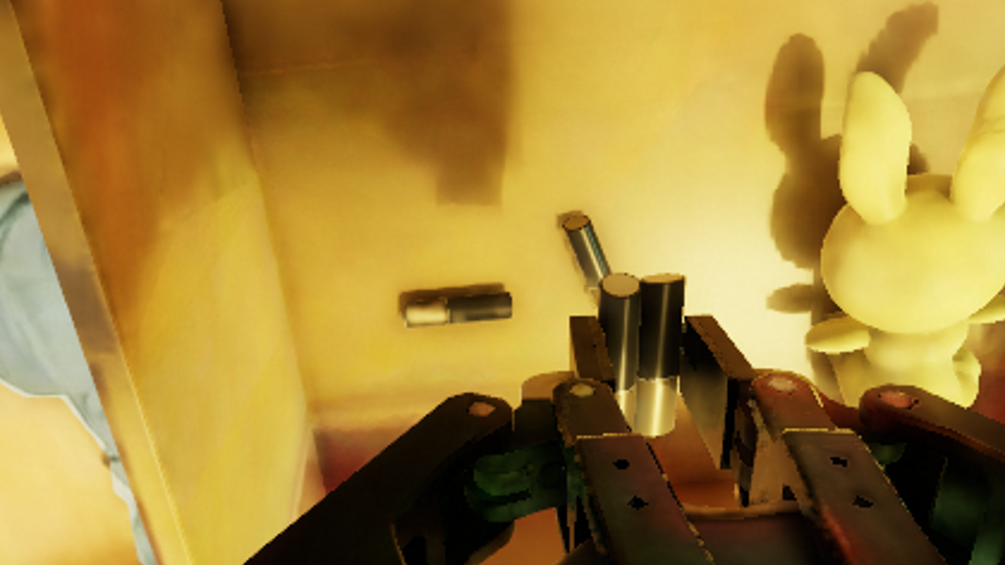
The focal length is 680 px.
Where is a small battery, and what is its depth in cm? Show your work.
Location: (652, 398)
Edges: (657, 435), (663, 272)
Apparent size = sqrt((663 - 657)**2 + (435 - 272)**2) = 163 px
True size ~ 4.3 cm
Depth = focal length * true size / apparent size = 680 * 4.3 / 163 = 17.9 cm
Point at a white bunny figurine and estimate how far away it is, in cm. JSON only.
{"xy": [939, 233], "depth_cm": 21.6}
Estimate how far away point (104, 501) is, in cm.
51.7
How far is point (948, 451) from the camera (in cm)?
10.9
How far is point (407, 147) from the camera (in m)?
0.24
